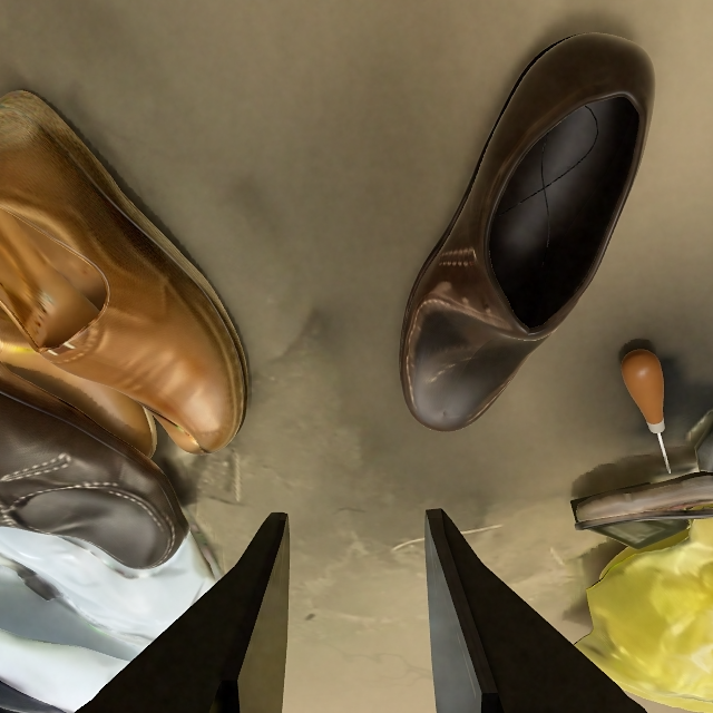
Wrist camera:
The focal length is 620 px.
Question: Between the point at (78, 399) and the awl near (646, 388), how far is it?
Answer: 41.8 cm

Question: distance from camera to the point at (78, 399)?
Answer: 47.4 cm

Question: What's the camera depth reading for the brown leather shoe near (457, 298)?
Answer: 36.6 cm

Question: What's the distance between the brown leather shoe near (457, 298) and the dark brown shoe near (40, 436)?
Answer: 30.0 cm

